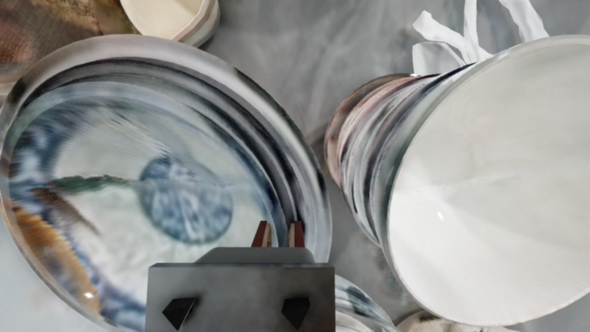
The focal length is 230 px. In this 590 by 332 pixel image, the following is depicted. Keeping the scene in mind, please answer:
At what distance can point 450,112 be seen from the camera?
135mm

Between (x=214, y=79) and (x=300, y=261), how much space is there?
0.340 ft

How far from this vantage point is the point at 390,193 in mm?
89

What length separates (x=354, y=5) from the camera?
0.207 metres

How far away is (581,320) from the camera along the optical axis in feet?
1.070

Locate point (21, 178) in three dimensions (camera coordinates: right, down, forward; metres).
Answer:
(-0.156, 0.007, 0.129)

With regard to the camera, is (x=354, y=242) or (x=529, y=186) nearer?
(x=529, y=186)

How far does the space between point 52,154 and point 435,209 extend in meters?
0.244

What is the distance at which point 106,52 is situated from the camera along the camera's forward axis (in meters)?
0.113

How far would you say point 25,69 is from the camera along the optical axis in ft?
0.461

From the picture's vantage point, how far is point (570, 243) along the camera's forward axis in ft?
0.400

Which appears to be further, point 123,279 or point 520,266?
point 123,279

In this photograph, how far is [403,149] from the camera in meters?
0.085

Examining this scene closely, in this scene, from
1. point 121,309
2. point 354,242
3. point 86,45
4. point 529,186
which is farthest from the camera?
point 354,242

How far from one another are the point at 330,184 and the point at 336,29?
158 millimetres

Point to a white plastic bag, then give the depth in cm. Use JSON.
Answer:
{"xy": [473, 49], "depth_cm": 20.9}

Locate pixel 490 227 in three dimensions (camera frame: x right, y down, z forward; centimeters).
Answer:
(12.6, 4.0, 14.6)

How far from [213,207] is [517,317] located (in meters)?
0.187
